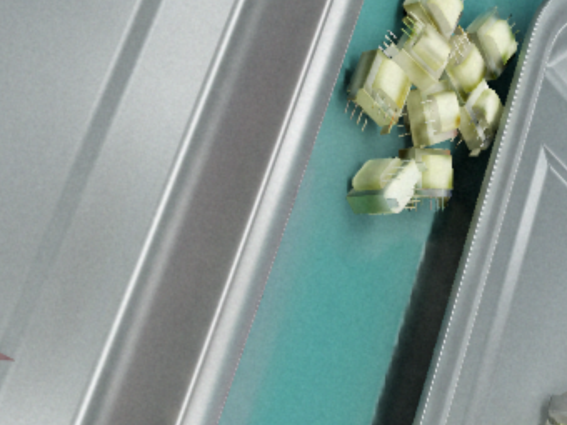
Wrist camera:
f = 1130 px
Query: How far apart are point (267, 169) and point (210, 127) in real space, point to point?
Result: 0.02 meters
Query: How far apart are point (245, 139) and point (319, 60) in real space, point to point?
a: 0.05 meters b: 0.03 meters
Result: b
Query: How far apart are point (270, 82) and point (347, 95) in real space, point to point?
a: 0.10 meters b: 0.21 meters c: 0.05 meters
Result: c
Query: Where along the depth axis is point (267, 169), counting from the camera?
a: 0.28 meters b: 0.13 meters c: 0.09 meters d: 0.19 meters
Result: a
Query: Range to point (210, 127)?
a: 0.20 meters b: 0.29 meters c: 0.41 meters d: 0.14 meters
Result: b
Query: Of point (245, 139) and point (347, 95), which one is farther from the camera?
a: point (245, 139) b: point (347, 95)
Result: b
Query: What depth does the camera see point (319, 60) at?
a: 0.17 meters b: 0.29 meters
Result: b
